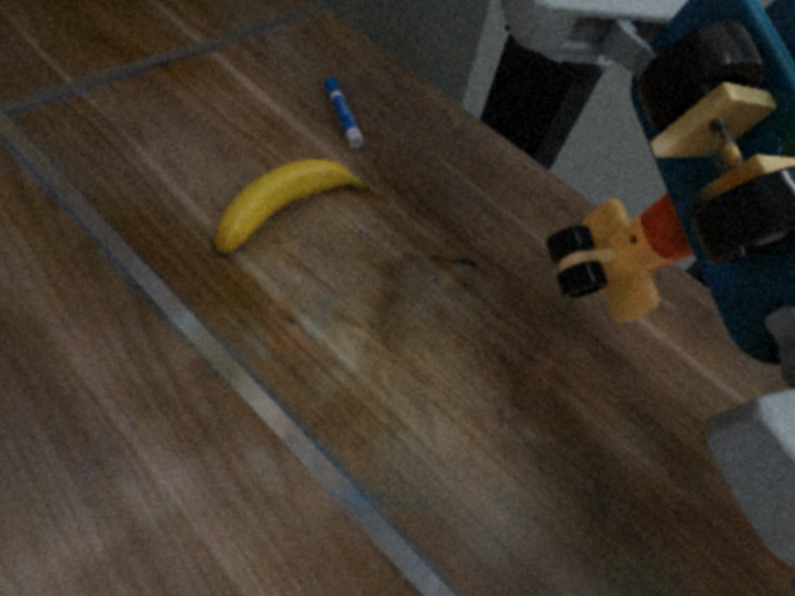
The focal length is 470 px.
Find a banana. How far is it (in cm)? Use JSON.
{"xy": [252, 218], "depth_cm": 47.2}
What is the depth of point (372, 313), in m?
0.468
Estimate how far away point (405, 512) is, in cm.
37.8
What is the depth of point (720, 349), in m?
0.520
